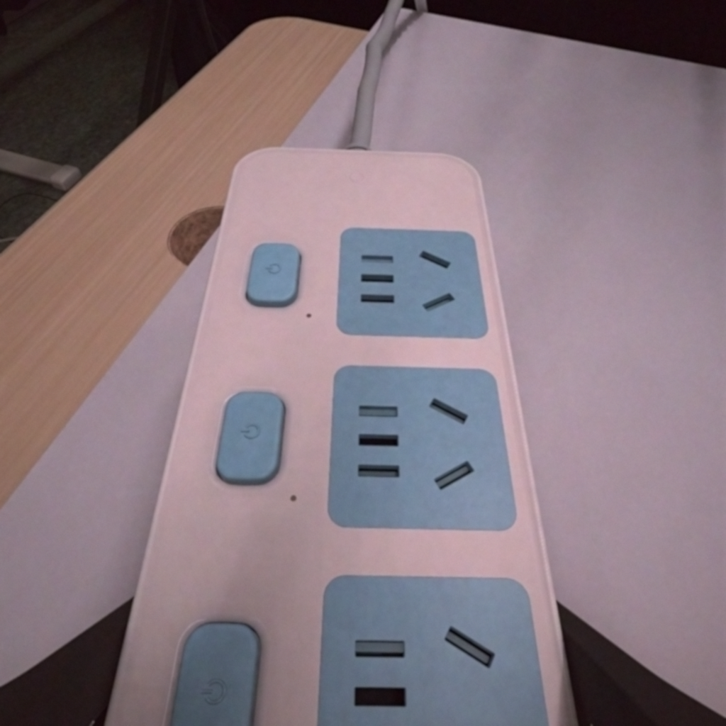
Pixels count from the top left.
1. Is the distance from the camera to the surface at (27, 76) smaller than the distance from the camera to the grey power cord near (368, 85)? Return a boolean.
false
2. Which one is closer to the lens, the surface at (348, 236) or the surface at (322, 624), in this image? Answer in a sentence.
In this photo, of the surface at (348, 236) and the surface at (322, 624), the one closer to the camera is the surface at (322, 624).
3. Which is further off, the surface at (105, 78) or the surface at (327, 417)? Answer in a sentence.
Between the surface at (327, 417) and the surface at (105, 78), the one that lies farther from the camera is the surface at (105, 78).
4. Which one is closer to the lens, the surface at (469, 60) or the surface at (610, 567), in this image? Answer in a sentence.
The surface at (469, 60) and the surface at (610, 567) differ in depth, and the closer of them is the surface at (610, 567).
